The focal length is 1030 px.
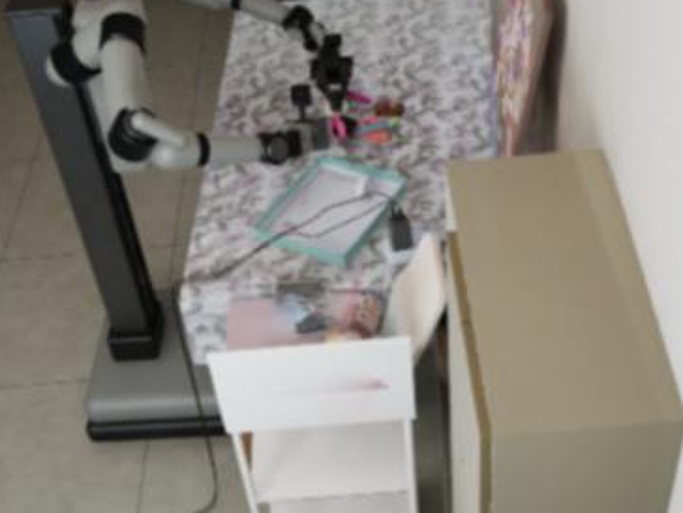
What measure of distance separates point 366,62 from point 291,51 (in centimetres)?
23.0

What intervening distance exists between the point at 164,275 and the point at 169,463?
2.602ft

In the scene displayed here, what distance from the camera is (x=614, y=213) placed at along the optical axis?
156.3 cm

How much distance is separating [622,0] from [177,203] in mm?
2391

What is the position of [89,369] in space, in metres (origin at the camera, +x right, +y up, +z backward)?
(-0.762, -0.340, -3.090)

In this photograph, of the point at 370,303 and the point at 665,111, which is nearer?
the point at 665,111

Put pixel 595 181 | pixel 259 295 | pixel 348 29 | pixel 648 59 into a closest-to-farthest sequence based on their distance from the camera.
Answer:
pixel 648 59 → pixel 595 181 → pixel 259 295 → pixel 348 29

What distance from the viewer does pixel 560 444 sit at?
127.3 centimetres

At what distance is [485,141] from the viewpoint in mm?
2514

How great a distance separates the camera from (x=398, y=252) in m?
2.19

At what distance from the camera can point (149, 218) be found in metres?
3.63

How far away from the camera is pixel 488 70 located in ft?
9.05

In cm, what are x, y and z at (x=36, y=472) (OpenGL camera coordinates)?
(-83.9, -59.4, -280.4)

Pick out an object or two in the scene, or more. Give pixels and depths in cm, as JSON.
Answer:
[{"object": "flower painting", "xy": [524, 4], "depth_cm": 224.0}, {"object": "white storage trolley", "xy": [301, 425], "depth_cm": 201.0}]

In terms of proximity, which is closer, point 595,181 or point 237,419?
point 595,181

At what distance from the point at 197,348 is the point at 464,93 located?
98.8cm

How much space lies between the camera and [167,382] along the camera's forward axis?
107.88 inches

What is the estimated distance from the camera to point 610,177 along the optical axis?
163.0cm
